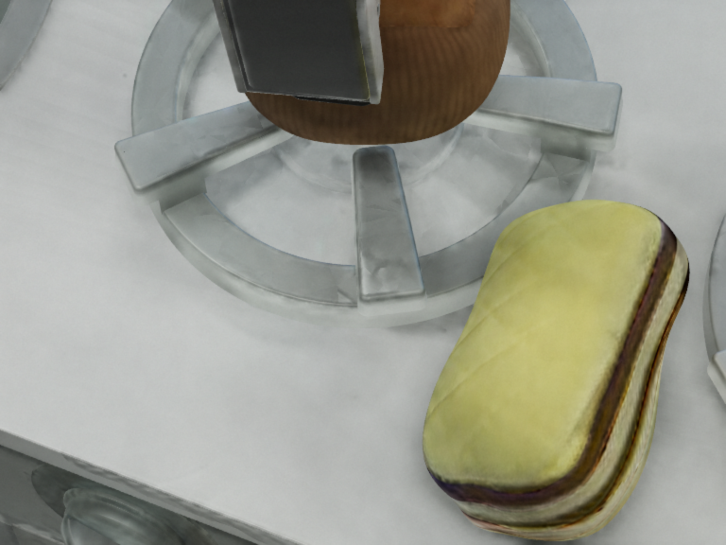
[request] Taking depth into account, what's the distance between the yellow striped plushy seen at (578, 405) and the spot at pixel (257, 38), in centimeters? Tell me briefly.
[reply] It comes to 13.0 cm.
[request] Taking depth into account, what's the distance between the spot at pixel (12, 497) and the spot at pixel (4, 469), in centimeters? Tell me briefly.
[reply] It comes to 2.1 cm.
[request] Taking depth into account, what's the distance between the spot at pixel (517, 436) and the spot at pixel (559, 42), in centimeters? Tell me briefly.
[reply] It comes to 14.3 cm.
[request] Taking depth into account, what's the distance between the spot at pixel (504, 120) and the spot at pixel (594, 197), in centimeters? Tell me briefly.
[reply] It comes to 3.5 cm.
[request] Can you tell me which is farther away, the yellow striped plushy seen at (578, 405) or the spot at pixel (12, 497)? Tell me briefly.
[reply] The spot at pixel (12, 497) is further.
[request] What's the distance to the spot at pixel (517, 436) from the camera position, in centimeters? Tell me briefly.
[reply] The spot at pixel (517, 436) sits about 58.4 cm away.
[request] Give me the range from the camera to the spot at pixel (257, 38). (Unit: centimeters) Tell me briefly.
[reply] Close to 52.0 cm.
